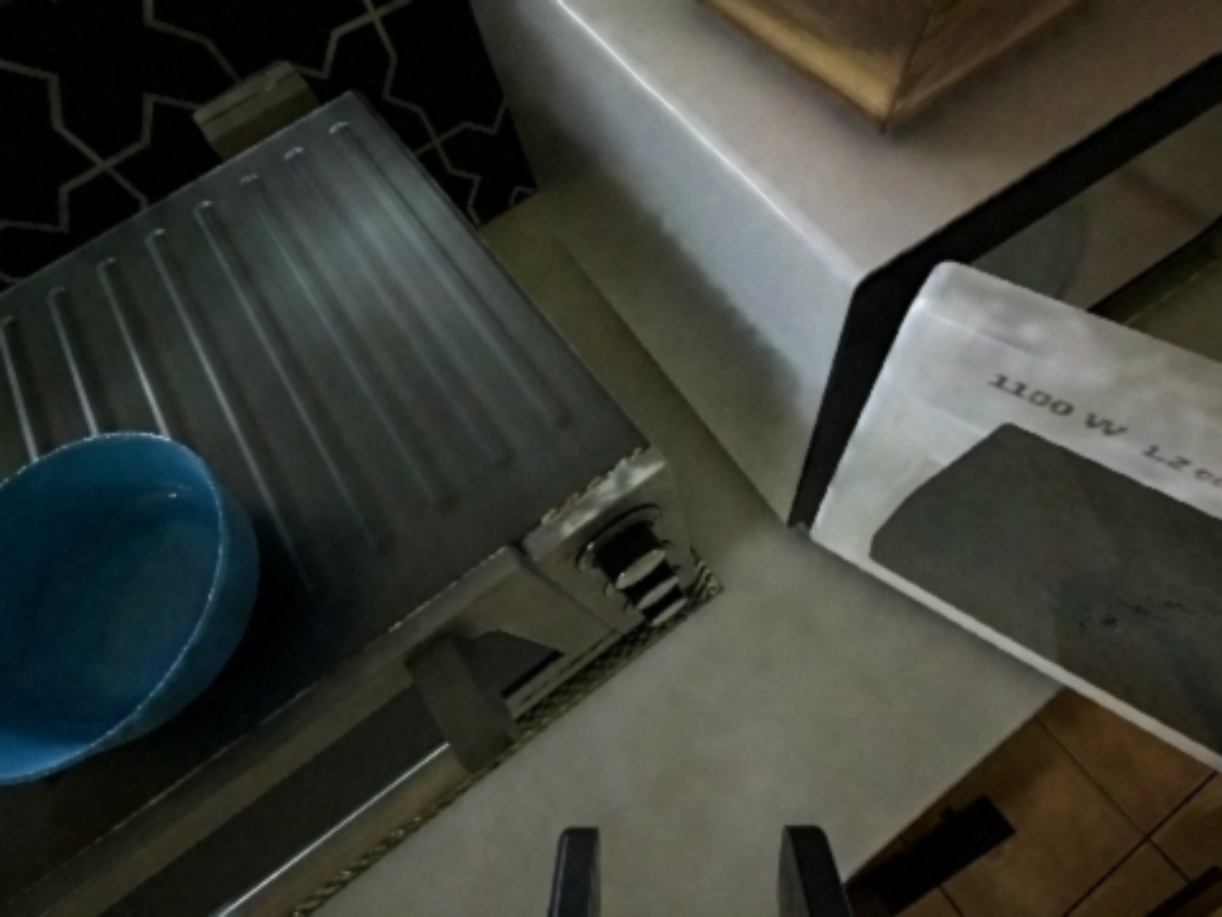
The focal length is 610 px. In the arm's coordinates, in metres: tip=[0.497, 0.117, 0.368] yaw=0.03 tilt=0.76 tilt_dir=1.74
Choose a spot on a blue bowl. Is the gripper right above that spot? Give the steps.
Blue bowl: at (44, 607)
Spot straight below the gripper: (721, 752)
Error right in the image ≈ -0.257 m
Error up in the image ≈ 0.063 m
Image right, in the arm's axes = (cos(yaw), sin(yaw)) = (cos(0.03), sin(0.03)) = (1.000, 0.030)
Image up, in the arm's axes = (-sin(yaw), cos(yaw)) = (-0.030, 1.000)
Move = error right × image right + error up × image up = -0.257 × (1.000, 0.030) + 0.063 × (-0.030, 1.000) = (-0.259, 0.055) m
Target = tip + move = (0.497, 0.117) + (-0.259, 0.055) = (0.238, 0.172) m
Length of the move = √((-0.259)² + 0.055²) = 0.265 m
Lined up (within 0.02 m)? 0.265 ≥ 0.02, so no
